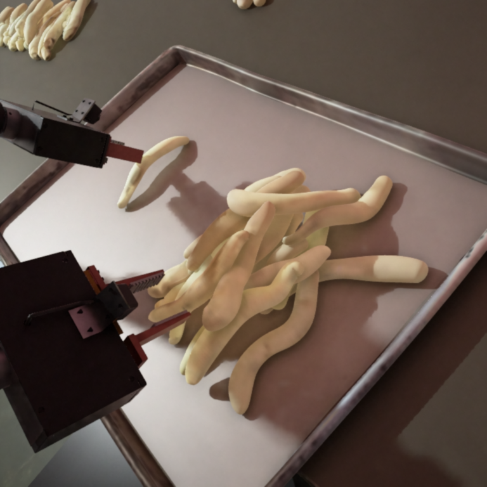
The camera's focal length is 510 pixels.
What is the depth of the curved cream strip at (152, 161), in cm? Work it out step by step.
Real size: about 12.2 cm
Edge pixels: (121, 193), (178, 136)
Size in the image = sqrt((178 - 121)^2 + (193 - 136)^2) = 81 px
Distance = focal length * real size / size in the image = 510 * 12.2 / 81 = 76.8 cm
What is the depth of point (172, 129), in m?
0.83
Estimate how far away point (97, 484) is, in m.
1.13
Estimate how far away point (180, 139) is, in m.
0.77
